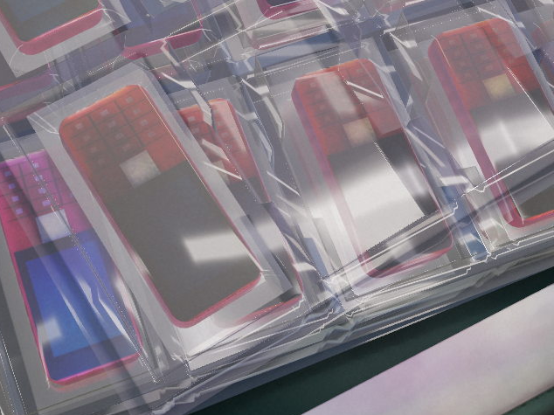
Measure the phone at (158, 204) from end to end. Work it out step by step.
Real size ≈ 12.7 cm
Opposite edges: (91, 92), (232, 325)
Size in pixels = √((232 - 91)² + (325 - 92)²) = 272 px
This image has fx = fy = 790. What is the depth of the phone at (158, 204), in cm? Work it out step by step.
Distance from the camera = focal length × real size / size in pixels = 790 × 12.7 / 272 = 36.9 cm
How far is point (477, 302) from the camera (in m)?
0.432
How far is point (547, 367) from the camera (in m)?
0.421
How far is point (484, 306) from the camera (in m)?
0.432
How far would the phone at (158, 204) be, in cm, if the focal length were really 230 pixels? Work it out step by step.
Distance from the camera = focal length × real size / size in pixels = 230 × 12.7 / 272 = 10.7 cm
